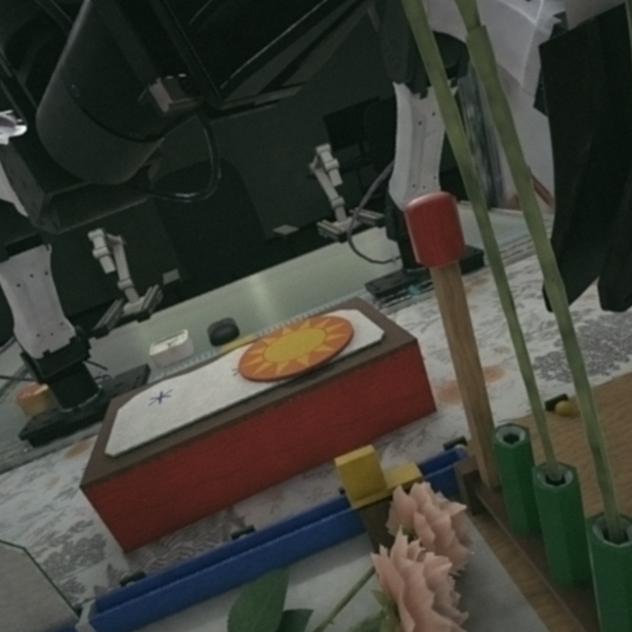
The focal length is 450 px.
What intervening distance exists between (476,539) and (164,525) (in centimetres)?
28.0

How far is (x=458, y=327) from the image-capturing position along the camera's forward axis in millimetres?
252

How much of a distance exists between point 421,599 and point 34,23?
33.8 cm

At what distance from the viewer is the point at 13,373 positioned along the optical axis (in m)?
1.163

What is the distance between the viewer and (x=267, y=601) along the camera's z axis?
27.2cm

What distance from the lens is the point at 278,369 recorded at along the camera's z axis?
444 millimetres

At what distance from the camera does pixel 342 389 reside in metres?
0.425

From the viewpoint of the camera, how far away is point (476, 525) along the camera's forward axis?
0.312 meters

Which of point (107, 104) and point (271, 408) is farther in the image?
point (271, 408)

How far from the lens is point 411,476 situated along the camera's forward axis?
12.00 inches

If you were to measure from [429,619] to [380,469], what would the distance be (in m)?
0.094

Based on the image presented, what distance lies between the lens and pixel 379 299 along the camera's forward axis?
2.608ft

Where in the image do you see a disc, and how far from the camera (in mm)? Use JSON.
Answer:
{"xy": [311, 343], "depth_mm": 473}

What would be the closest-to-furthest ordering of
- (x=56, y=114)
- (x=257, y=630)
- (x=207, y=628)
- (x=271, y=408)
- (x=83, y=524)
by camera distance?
(x=56, y=114) → (x=257, y=630) → (x=207, y=628) → (x=271, y=408) → (x=83, y=524)

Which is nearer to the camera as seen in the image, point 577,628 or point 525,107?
point 577,628

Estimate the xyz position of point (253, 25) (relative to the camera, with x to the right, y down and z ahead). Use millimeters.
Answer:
(-23, -106, 169)

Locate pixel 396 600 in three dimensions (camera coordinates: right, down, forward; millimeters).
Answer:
(43, 152, 238)

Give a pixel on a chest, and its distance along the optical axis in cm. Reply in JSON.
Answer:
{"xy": [272, 440], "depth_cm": 42.2}

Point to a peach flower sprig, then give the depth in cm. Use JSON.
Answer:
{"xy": [432, 624], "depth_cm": 22.0}

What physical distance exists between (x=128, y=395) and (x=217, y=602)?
11.25 inches

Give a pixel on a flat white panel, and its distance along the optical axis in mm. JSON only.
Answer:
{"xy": [200, 396], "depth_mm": 458}
